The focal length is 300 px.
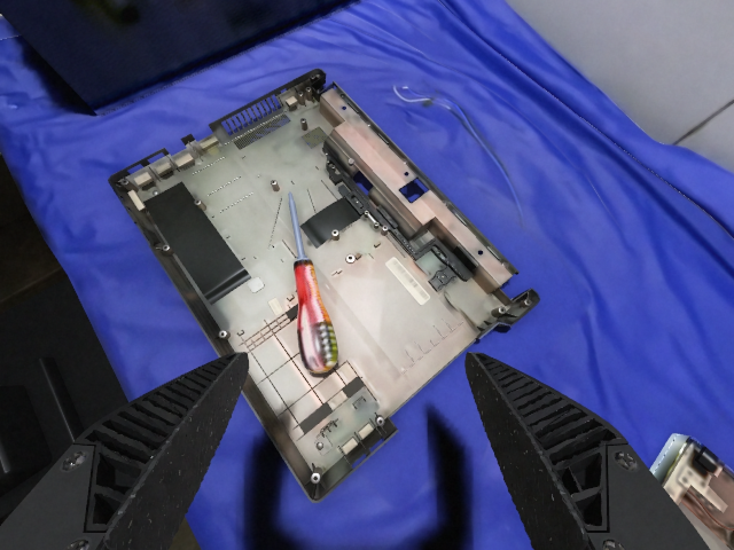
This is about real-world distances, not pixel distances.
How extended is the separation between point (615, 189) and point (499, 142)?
0.431 feet

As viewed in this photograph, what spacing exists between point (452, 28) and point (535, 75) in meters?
0.122

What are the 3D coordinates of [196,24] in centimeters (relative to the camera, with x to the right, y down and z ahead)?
(-17.8, -26.1, 31.7)

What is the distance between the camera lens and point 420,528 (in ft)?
0.739

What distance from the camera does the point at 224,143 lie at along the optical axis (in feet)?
1.045

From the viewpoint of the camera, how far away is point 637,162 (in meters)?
0.321

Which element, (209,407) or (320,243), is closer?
(209,407)

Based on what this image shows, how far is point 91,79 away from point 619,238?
1.804 ft

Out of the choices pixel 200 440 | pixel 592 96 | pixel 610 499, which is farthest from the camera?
pixel 592 96

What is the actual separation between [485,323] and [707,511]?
203 millimetres

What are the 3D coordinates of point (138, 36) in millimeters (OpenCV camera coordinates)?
(-223, -233, 296)

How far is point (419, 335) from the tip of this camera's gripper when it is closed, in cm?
12.9

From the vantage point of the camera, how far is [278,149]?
319mm

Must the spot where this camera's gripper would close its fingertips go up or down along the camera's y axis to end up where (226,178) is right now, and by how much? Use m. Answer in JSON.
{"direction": "up", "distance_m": 0.125}

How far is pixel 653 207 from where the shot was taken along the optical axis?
0.319 metres

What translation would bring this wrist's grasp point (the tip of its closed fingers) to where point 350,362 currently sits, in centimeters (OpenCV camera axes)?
(-1.0, 4.6, 10.6)

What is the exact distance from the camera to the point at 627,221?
31.3 cm

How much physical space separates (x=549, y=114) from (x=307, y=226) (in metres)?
0.308

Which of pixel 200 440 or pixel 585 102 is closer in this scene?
pixel 200 440

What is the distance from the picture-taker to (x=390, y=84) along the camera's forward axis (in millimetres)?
360

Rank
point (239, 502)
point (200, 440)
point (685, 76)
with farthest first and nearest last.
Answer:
1. point (685, 76)
2. point (239, 502)
3. point (200, 440)

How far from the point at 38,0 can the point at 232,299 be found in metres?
0.283

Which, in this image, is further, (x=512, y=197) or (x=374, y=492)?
(x=512, y=197)

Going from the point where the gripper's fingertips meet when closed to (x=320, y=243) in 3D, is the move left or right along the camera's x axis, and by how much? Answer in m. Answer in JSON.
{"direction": "left", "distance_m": 0.040}

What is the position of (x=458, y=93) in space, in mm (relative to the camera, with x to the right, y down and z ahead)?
(108, -215, 359)

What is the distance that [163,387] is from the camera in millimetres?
103

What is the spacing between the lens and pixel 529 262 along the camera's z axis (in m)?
0.295
